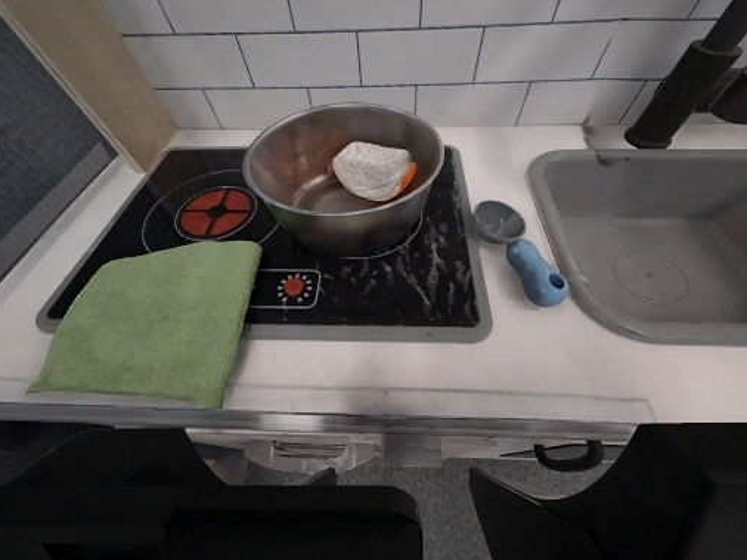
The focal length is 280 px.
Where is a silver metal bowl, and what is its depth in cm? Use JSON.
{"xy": [275, 173], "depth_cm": 19.5}
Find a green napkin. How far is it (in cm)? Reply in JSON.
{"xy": [188, 347], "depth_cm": 15.0}
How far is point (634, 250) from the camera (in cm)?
27.4
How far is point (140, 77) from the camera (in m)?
0.247
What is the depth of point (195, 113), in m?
0.278
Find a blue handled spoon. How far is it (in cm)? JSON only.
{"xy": [526, 260], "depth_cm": 16.8}
